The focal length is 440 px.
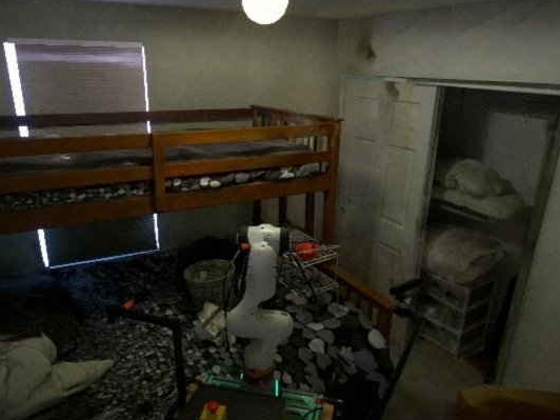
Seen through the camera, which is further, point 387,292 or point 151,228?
point 387,292

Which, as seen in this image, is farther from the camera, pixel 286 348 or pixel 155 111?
pixel 155 111

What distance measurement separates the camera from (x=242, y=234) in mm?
1708

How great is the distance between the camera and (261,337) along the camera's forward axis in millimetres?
1621

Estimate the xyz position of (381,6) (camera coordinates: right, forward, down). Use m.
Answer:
(0.610, 2.744, -1.221)

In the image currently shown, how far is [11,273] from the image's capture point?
2.878 metres

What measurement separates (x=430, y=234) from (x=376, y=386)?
1.442 metres

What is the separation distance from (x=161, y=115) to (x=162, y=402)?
6.254 ft

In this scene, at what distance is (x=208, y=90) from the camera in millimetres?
3220

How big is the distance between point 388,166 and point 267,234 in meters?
1.866

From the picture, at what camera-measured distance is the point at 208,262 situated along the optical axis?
100.42 inches

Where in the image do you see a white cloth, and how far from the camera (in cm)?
(210, 330), 210.4 cm

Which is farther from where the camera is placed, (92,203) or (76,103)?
(76,103)

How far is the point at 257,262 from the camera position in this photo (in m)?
1.617

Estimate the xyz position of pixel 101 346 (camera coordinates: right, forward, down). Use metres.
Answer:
(-0.884, 2.140, 0.679)

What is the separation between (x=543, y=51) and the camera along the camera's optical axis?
2.269 metres

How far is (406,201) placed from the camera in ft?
10.516

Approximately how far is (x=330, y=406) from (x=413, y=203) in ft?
5.817
